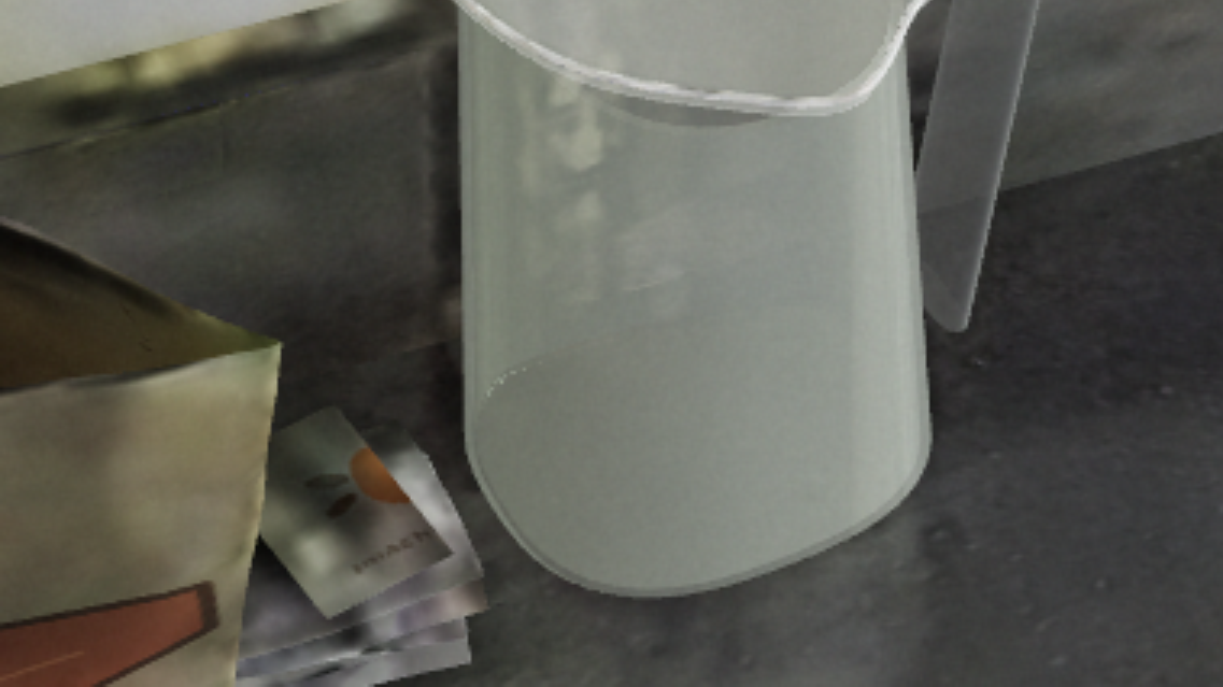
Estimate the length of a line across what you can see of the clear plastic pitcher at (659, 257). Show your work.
Actual size: about 12.0 cm
Endpoints: (461, 261), (983, 252)
Size in the image = sqrt((983 - 461)^2 + (261 - 252)^2) = 522 px
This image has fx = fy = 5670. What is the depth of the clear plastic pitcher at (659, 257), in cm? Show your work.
Depth = focal length * actual size / size in the image = 5670 * 12.0 / 522 = 130.3 cm
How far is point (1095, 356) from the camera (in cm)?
133.0
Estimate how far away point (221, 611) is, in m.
1.009
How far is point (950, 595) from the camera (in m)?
1.279
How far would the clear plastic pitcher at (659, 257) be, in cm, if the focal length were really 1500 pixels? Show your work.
Depth = focal length * actual size / size in the image = 1500 * 12.0 / 522 = 34.5 cm
